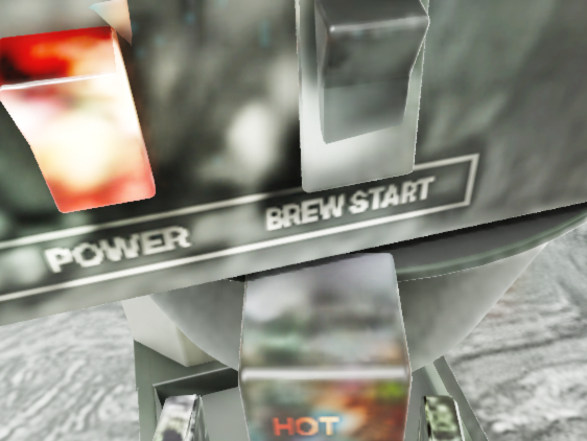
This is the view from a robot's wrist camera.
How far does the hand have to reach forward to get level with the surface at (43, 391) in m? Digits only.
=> 0.253
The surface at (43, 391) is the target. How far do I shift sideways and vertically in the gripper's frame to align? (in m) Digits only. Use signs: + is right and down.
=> [-0.224, 0.246]
